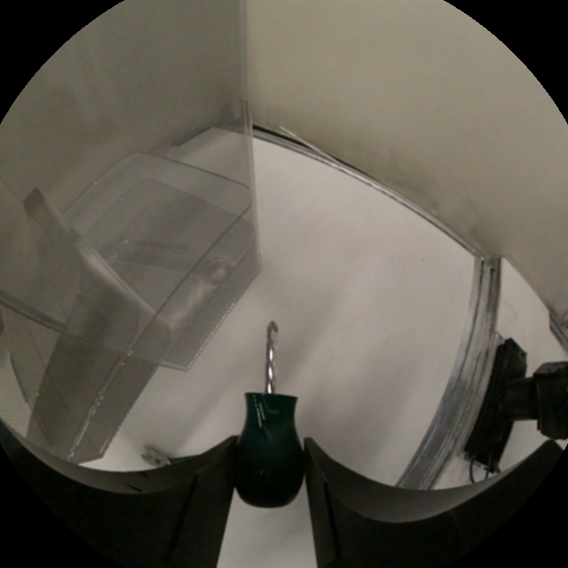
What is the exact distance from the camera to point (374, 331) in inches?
9.89

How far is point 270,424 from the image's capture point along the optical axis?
85mm

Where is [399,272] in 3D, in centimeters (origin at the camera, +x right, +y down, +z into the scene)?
(16.3, -1.6, 28.8)

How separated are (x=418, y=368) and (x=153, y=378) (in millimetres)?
319

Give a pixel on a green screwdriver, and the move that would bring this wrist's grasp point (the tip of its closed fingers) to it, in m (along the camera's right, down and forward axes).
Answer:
(264,462), offset (0.000, -0.004, -0.025)

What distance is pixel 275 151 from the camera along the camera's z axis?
0.404m

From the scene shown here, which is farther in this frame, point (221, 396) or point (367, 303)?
point (367, 303)

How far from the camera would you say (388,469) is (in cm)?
17.7

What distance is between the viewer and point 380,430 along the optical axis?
0.199 meters

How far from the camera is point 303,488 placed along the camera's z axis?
170mm

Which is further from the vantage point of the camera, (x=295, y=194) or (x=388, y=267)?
(x=295, y=194)

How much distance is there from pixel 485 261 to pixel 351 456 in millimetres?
439

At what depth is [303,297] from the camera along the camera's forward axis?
0.268 metres

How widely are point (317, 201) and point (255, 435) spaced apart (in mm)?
331

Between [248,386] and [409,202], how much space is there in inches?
16.78

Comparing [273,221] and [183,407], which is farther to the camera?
[273,221]

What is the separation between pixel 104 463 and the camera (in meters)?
0.155

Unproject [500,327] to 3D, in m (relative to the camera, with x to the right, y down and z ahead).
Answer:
(0.367, 0.074, 0.248)
